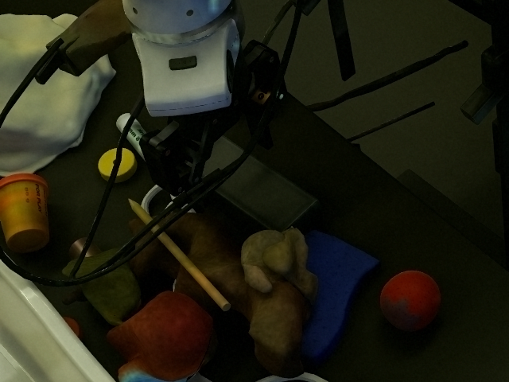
> Would you mind estimating how wide the red ball at [404, 309] is?
Approximately 4.9 cm.
> Depth to the thin wooden stick at [166, 241], please.
Around 113.7 cm.
> Please report the distance between the lens and the red ball at [404, 309].
The red ball at [404, 309] sits about 108.2 cm away.
